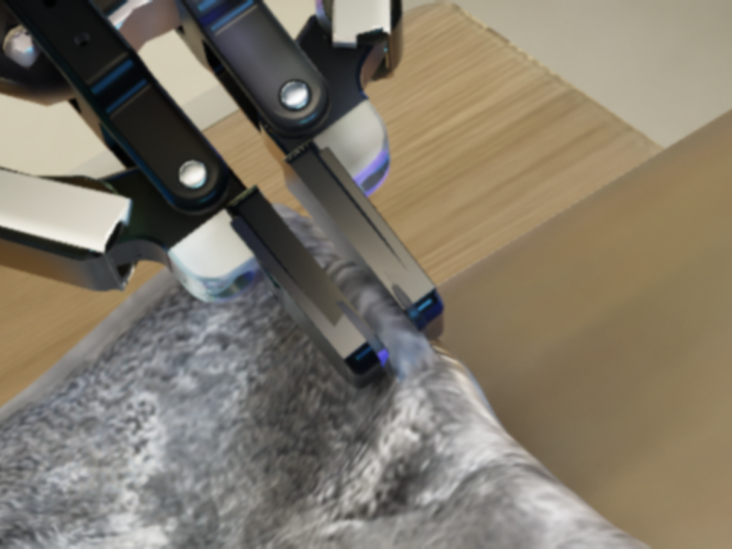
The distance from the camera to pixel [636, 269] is 58.5 centimetres.
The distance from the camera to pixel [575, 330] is 57.6 centimetres.
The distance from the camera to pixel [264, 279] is 54.2 centimetres.
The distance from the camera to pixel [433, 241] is 89.5 centimetres.
